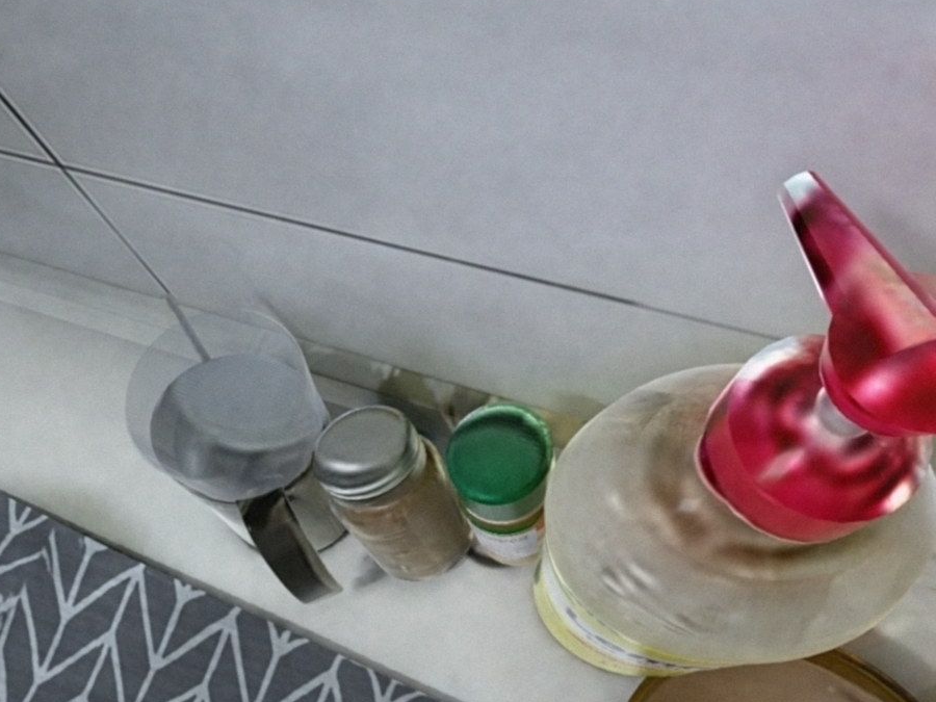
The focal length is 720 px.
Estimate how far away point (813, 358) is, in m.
0.14
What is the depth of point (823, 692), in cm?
30.6
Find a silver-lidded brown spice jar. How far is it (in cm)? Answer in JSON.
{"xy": [427, 538], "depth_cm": 32.2}
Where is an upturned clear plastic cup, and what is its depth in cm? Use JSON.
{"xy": [227, 434], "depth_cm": 26.3}
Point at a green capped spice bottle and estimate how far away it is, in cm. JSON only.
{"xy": [533, 534], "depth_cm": 30.5}
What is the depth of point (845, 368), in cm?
10.6
